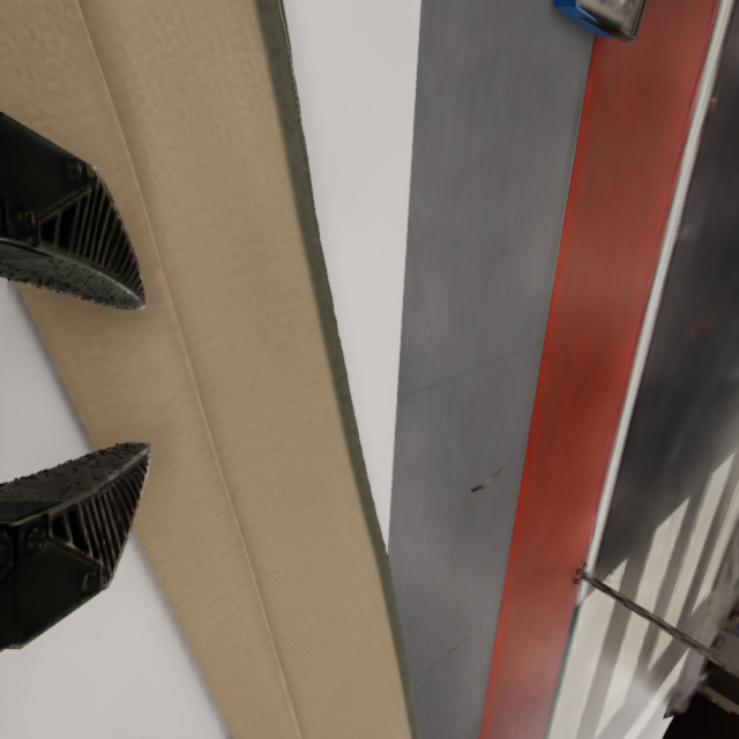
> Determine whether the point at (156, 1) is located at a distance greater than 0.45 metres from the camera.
no
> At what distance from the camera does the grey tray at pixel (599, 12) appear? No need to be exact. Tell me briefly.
Roughly 1.56 metres from the viewpoint.
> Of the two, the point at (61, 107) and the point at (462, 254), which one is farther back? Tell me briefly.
The point at (462, 254), it's more distant.
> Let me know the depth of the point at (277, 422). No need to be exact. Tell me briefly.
Approximately 0.29 metres.
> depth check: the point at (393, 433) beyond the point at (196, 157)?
yes
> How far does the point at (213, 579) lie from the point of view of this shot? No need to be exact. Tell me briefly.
Looks like 0.29 metres.
